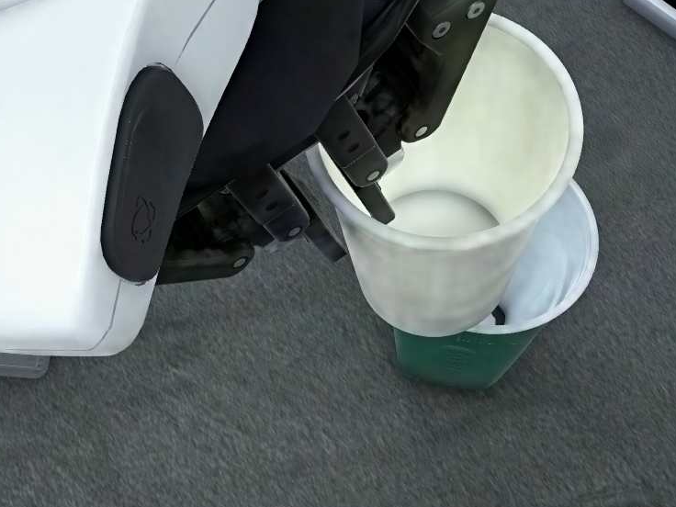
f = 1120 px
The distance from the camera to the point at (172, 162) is 17 cm.
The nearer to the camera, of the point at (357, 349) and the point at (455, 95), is the point at (455, 95).
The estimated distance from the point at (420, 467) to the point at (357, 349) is 7 cm.
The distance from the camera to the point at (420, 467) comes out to 57 cm.
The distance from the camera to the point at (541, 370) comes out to 59 cm.
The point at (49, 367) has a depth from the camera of 58 cm.
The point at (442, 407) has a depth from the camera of 58 cm.
